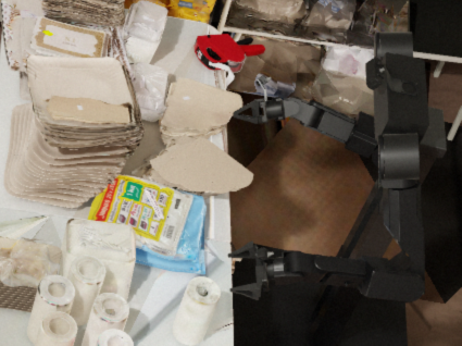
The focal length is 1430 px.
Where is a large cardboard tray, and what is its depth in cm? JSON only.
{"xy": [100, 81], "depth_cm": 412.3}
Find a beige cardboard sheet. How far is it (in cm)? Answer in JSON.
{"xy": [212, 167], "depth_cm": 424.8}
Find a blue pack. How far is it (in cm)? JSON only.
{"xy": [186, 241], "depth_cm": 404.2}
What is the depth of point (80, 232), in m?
3.848
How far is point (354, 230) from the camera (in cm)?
436.4
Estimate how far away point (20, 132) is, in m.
4.213
